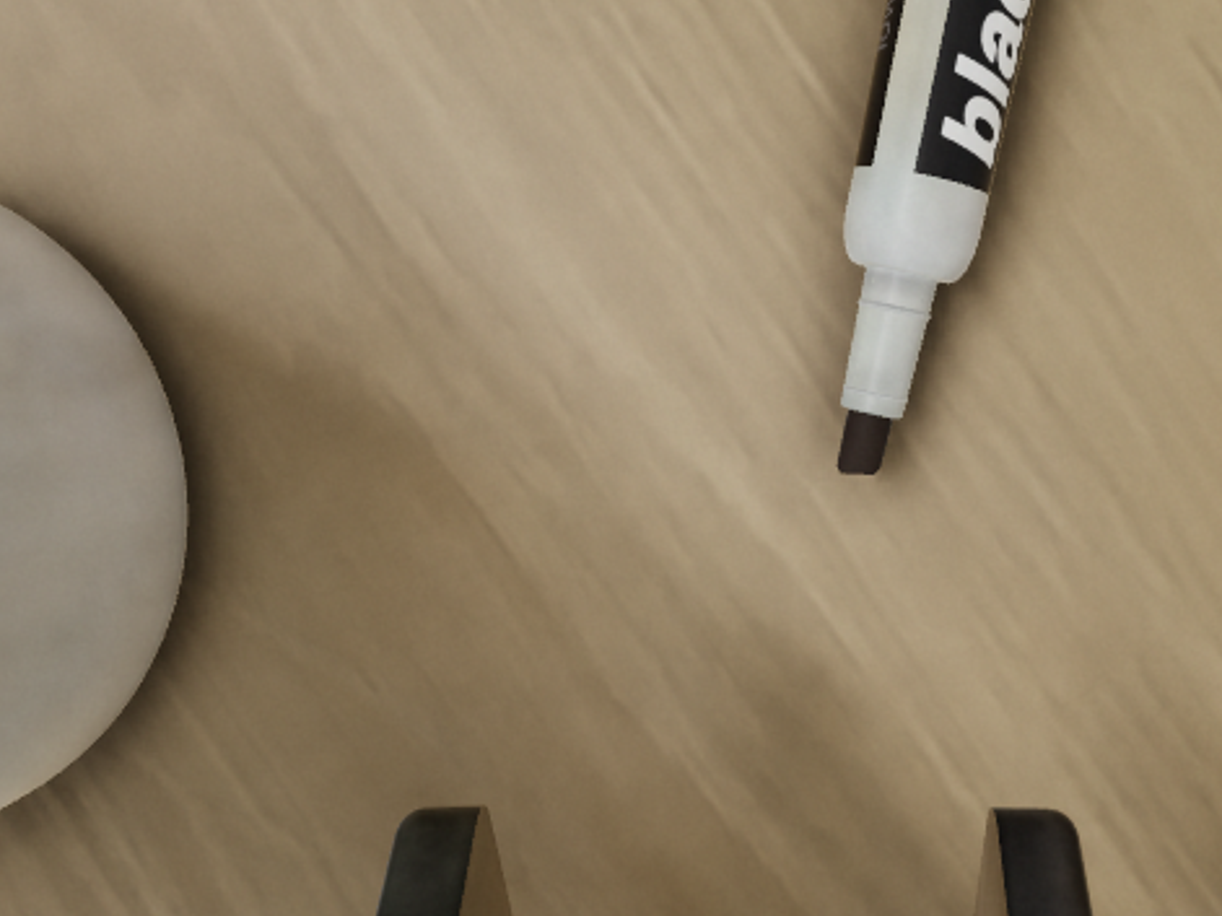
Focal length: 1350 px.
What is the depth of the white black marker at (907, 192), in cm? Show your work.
Physical size ≈ 1.7 cm
Endpoints: (851, 180), (985, 210)
Size in pixels = √((985 - 851)² + (210 - 180)²) = 137 px
Depth = focal length · physical size / size in pixels = 1350 · 1.7 / 137 = 16.8 cm
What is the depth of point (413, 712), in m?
0.185
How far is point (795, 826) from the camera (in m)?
0.185
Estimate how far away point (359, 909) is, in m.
0.187
